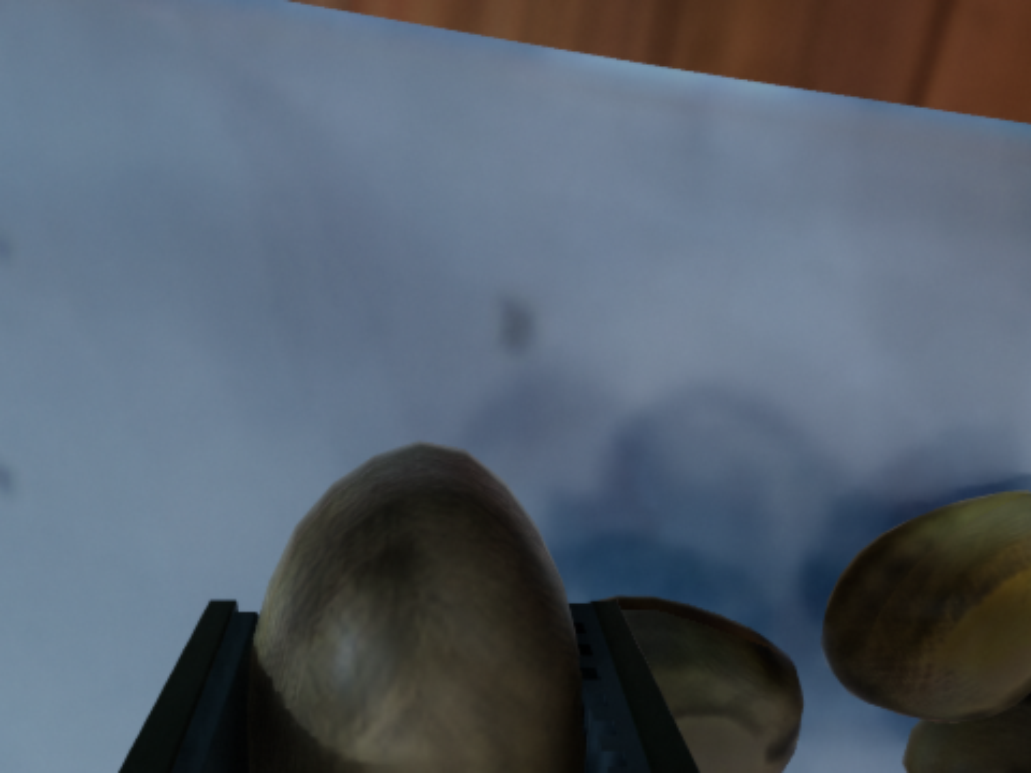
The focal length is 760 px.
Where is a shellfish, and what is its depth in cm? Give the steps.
Position in the image: (971, 589)
Opposite edges: (956, 502), (956, 720)
Apparent size = 720 - 502 = 218 px
True size: about 3.9 cm
Depth = focal length * true size / apparent size = 760 * 3.9 / 218 = 13.6 cm
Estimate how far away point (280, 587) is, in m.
0.088
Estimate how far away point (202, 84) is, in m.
0.128
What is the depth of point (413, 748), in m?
0.077
